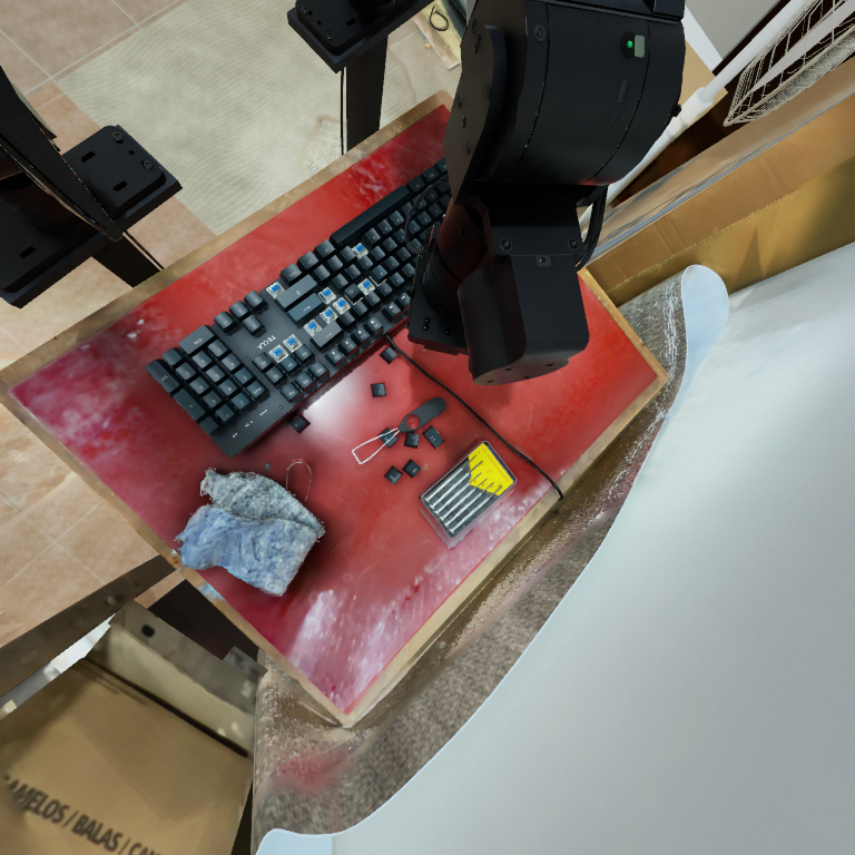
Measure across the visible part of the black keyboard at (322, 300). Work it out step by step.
True size ≈ 13.1 cm
Endpoints: (296, 264), (362, 355)
Size in the image = √((362 − 296)² + (355 − 264)²) = 112 px
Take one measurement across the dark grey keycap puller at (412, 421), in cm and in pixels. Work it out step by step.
True size ≈ 7.8 cm
Endpoints: (395, 433), (444, 400)
Size in the image = √((444 − 395)² + (433 − 400)²) = 59 px
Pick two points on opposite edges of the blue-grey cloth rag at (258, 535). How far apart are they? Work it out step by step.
True size ≈ 12.1 cm
Endpoints: (197, 509), (306, 556)
Size in the image = √((306 − 197)² + (556 − 509)²) = 119 px
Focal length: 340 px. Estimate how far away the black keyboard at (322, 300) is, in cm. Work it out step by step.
Depth = focal length × true size ÷ size in the image = 340 × 13.1 ÷ 112 = 39.8 cm
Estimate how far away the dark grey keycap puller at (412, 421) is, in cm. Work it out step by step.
Depth = focal length × true size ÷ size in the image = 340 × 7.8 ÷ 59 = 44.9 cm
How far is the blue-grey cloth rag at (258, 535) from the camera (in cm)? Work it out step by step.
Depth = focal length × true size ÷ size in the image = 340 × 12.1 ÷ 119 = 34.6 cm
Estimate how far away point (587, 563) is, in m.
0.387
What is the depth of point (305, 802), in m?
0.308
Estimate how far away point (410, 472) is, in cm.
42.8
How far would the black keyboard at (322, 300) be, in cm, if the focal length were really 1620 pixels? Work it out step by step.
Depth = focal length × true size ÷ size in the image = 1620 × 13.1 ÷ 112 = 189.5 cm
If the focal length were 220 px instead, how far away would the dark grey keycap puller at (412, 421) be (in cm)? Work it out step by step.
Depth = focal length × true size ÷ size in the image = 220 × 7.8 ÷ 59 = 29.1 cm
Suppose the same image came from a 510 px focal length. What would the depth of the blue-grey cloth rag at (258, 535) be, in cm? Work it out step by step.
Depth = focal length × true size ÷ size in the image = 510 × 12.1 ÷ 119 = 51.9 cm
